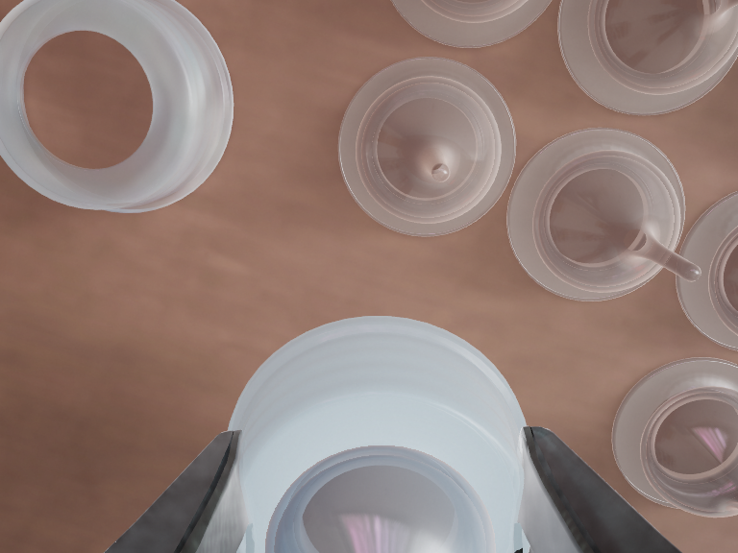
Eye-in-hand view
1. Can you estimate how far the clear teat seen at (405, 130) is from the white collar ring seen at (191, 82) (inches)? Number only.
1.5
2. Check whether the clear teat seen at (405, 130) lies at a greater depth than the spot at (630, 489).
no
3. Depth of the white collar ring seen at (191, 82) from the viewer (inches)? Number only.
4.9
